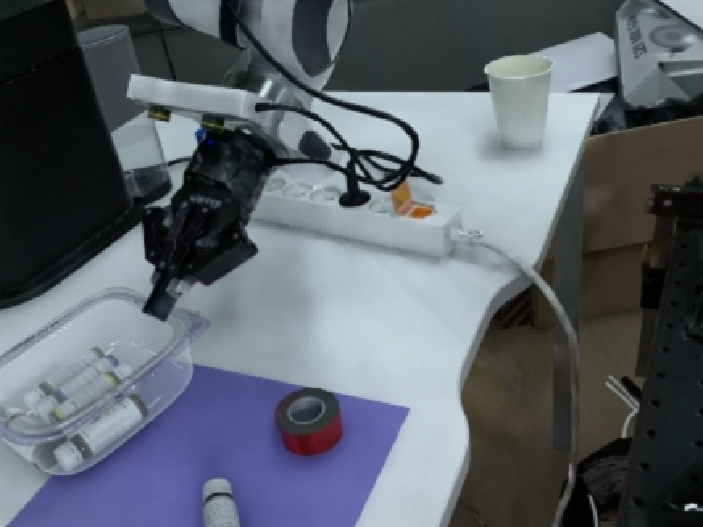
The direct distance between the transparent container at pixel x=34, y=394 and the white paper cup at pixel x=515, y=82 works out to 66 cm.
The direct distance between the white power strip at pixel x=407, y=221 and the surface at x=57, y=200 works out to 42 cm.
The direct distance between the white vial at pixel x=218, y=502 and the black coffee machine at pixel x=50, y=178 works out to 50 cm.
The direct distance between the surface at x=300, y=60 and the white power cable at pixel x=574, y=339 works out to 39 cm.
